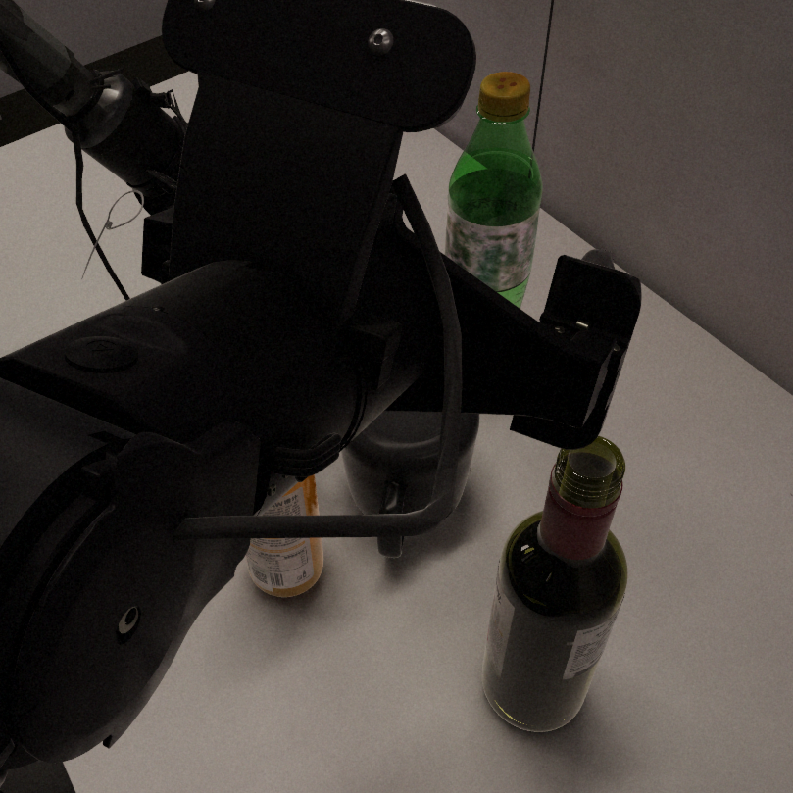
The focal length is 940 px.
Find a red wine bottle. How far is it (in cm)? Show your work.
Position in the image: (541, 618)
Opposite edges: (497, 571), (624, 594)
Size in the image = √((624 − 497)² + (594 − 571)²) = 129 px
True size ≈ 6.0 cm
Depth = focal length × true size / size in the image = 940 × 6.0 / 129 = 43.7 cm
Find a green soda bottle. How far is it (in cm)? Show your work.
Position in the image: (511, 184)
Opposite edges: (448, 196), (539, 209)
Size in the image = √((539 − 448)² + (209 − 196)²) = 92 px
True size ≈ 6.0 cm
Depth = focal length × true size / size in the image = 940 × 6.0 / 92 = 61.3 cm
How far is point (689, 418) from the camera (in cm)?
69.5
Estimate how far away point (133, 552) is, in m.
0.14
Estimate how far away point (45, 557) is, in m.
0.13
